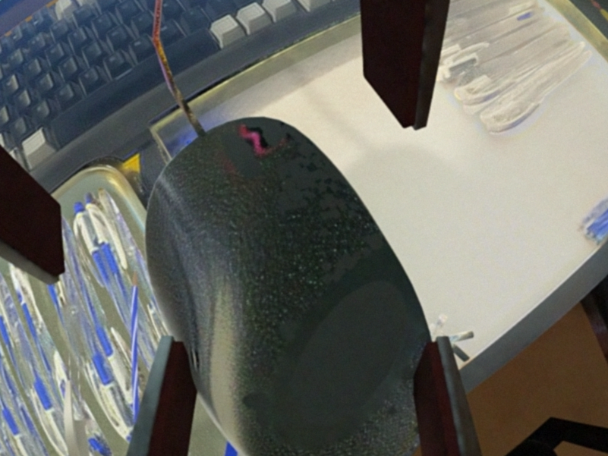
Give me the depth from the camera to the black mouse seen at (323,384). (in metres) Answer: 0.111 metres
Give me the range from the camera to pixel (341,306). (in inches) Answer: 4.8 inches
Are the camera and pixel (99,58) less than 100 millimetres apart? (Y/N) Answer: N
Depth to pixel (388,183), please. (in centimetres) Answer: 23.2 centimetres
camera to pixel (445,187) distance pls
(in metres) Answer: 0.230 metres
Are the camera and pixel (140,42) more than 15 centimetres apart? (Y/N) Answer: Y
